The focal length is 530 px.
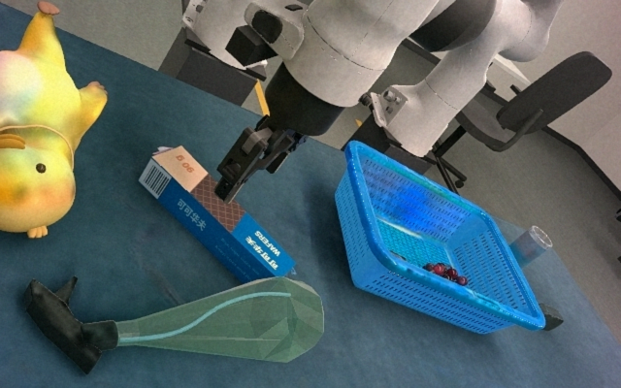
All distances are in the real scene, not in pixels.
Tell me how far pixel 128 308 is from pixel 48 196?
0.426 feet

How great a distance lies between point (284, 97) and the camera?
1.600 feet

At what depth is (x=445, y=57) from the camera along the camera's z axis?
3.853 feet

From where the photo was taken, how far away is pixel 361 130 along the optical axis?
132.9 centimetres

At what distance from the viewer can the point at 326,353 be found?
24.45 inches

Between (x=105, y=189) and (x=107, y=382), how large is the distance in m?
0.228

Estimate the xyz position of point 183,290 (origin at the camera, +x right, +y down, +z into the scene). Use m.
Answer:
(-0.134, 0.102, 0.558)

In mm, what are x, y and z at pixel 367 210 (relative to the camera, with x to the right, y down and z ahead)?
(77, 22, 712)

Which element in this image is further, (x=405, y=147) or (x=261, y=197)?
(x=405, y=147)

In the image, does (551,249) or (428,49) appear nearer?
(428,49)

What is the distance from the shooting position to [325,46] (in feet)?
1.449

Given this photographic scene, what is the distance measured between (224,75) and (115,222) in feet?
1.665

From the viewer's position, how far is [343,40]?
0.435 m

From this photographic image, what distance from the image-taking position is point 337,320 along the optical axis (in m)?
0.674

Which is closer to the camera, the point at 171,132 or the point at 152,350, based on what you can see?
the point at 152,350

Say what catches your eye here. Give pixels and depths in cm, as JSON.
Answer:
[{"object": "cup", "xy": [534, 242], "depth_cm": 105.5}, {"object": "green spray bottle", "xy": [258, 312], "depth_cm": 50.0}, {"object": "blue basket", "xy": [432, 303], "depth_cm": 76.9}, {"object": "wafer box", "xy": [234, 235], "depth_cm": 60.0}]

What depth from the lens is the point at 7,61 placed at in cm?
47.8

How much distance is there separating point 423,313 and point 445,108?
55.4 centimetres
